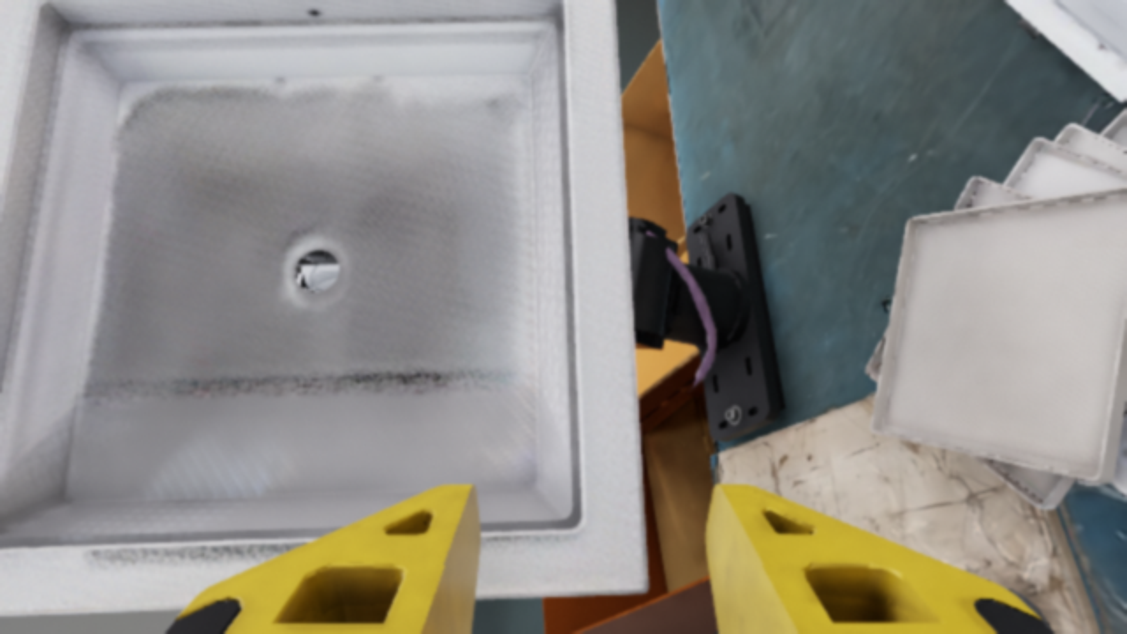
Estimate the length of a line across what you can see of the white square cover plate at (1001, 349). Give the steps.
Real size ≈ 12.4 cm
Opposite edges: (990, 459), (1036, 199)
Apparent size = √((1036 − 990)² + (459 − 199)²) = 264 px
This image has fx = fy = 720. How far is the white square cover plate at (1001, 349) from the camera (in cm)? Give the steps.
Depth = focal length × real size / apparent size = 720 × 12.4 / 264 = 33.8 cm
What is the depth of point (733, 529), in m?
0.093
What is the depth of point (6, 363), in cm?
15.4
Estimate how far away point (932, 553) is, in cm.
39.3
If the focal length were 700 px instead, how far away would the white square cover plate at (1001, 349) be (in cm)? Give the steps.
Depth = focal length × real size / apparent size = 700 × 12.4 / 264 = 32.9 cm
